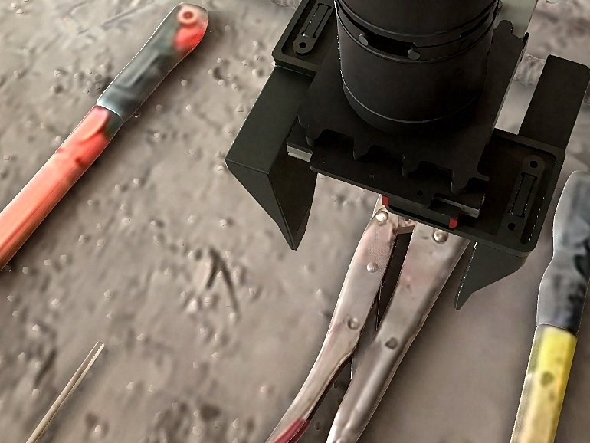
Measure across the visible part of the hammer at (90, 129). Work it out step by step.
Actual size ~ 2.1 cm
Edges: (81, 121), (108, 144)
Apparent size = sqrt((108 - 81)**2 + (144 - 121)**2) = 35 px
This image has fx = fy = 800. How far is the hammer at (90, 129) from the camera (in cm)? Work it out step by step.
Distance from the camera = focal length * actual size / apparent size = 800 * 2.1 / 35 = 48.0 cm
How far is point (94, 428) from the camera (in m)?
0.409
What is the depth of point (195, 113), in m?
0.503
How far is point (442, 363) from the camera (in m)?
0.427
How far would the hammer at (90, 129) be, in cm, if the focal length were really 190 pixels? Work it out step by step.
Distance from the camera = focal length * actual size / apparent size = 190 * 2.1 / 35 = 11.4 cm
